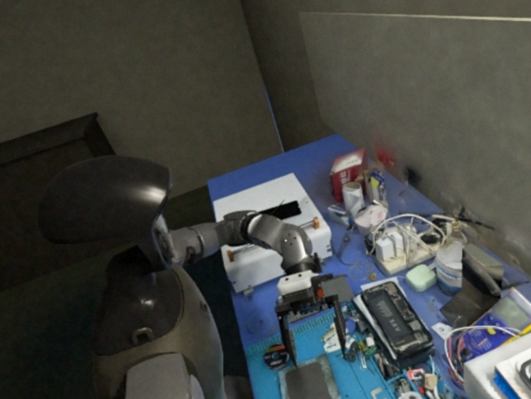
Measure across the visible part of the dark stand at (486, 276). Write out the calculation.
Actual span ≈ 7.5 cm
Endpoints: (462, 276), (502, 276)
Apparent span = 502 - 462 = 40 px
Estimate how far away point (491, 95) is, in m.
0.64
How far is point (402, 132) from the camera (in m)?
1.01
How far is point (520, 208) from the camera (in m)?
0.68
